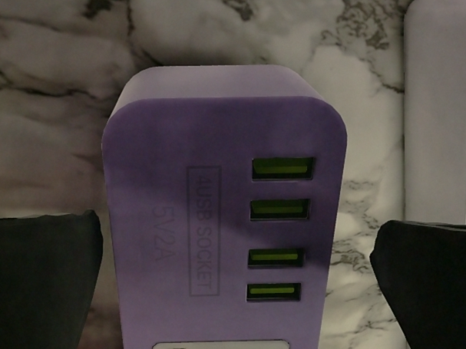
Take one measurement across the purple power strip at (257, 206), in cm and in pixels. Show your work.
True size ≈ 4.8 cm
Endpoints: (108, 206), (338, 206)
Size in the image = 338 − 108 = 230 px
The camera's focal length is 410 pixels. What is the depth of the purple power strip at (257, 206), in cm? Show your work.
Depth = focal length × true size / size in the image = 410 × 4.8 / 230 = 8.6 cm
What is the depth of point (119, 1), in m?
0.099
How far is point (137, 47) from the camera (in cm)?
10.5
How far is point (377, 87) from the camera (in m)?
0.143
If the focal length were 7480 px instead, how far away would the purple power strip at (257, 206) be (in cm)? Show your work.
Depth = focal length × true size / size in the image = 7480 × 4.8 / 230 = 156.1 cm
